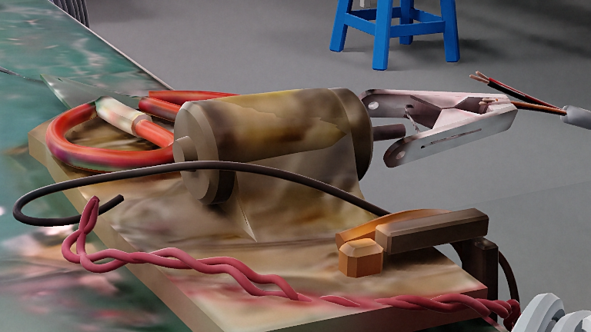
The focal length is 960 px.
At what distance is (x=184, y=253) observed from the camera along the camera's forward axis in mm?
271

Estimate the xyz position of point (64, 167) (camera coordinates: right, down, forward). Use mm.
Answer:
(-86, 1, 355)

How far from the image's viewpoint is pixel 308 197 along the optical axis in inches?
12.39

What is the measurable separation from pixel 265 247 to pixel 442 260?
0.177 feet

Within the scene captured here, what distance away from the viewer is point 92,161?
344mm

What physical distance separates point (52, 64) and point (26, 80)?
3.3 centimetres

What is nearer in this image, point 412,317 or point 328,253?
point 412,317

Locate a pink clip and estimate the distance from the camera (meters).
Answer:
[461,124], 0.351 meters

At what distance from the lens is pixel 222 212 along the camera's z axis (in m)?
0.320

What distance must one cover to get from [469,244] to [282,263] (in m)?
0.058

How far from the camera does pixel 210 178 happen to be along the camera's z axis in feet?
1.004

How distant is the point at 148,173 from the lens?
0.305 metres

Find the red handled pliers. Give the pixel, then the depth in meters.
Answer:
[98, 103], 0.403 meters

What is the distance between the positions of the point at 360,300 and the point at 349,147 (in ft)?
0.240

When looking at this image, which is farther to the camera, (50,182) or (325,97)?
(50,182)

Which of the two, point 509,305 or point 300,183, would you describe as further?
point 300,183

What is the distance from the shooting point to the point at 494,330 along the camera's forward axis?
0.880 feet

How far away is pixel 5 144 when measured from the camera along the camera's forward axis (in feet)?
1.344

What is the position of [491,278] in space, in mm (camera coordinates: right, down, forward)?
(59, 34, 290)
